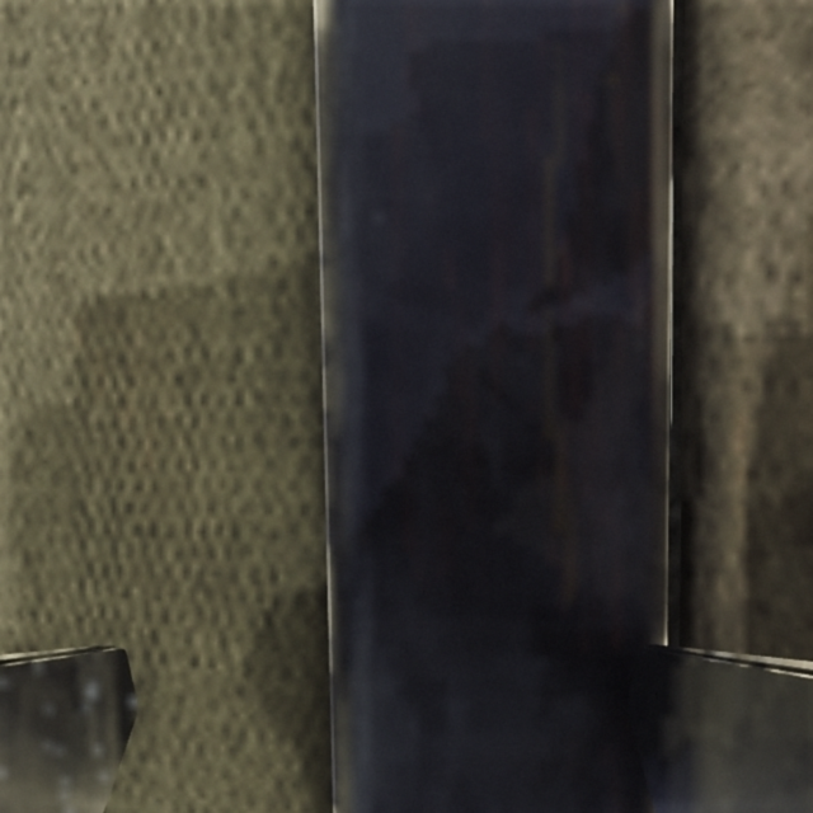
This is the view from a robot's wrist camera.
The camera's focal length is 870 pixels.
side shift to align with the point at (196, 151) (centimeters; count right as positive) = -3
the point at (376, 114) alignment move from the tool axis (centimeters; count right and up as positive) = [+0, +7]
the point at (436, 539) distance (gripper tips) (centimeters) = 2
